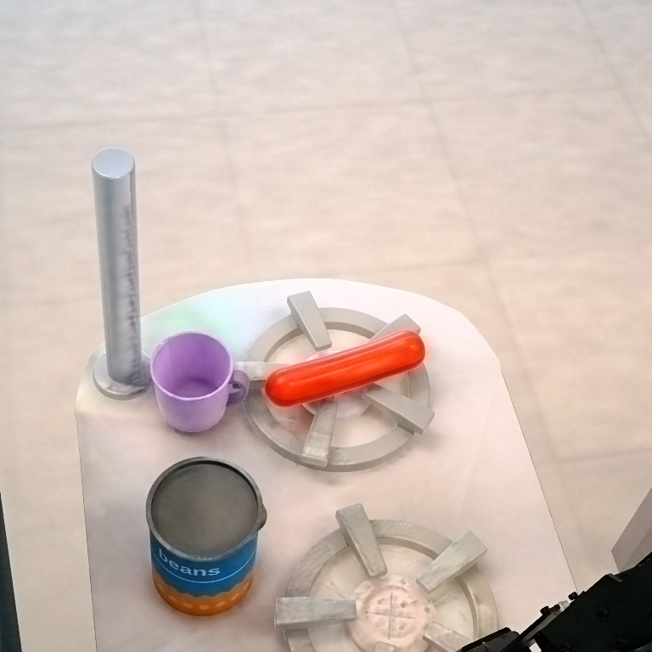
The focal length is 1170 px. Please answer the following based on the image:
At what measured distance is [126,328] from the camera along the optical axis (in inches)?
28.88

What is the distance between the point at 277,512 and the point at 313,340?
124 mm

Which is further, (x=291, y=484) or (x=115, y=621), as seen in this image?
(x=291, y=484)

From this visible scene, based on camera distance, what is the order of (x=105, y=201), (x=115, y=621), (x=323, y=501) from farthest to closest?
(x=323, y=501), (x=115, y=621), (x=105, y=201)

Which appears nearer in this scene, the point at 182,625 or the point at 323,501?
the point at 182,625

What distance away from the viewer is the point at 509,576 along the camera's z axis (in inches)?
28.75

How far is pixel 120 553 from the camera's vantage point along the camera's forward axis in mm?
716

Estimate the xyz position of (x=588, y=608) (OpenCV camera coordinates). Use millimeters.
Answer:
(100, 107, 443)

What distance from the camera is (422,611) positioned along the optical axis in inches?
27.48

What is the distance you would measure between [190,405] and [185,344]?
0.05 m

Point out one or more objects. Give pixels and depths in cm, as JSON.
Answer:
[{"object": "red hot dog", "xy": [391, 362], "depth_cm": 76.9}, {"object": "purple cup", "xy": [186, 390], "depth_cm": 78.7}]

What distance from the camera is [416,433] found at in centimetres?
78.1

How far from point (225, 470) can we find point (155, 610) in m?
0.10

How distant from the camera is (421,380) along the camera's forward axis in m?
0.80

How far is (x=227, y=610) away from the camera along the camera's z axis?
2.296 feet

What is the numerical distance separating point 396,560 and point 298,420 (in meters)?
0.12

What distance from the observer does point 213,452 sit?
30.08 inches

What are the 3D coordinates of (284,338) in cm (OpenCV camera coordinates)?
(-2.9, 0.9, 81.7)
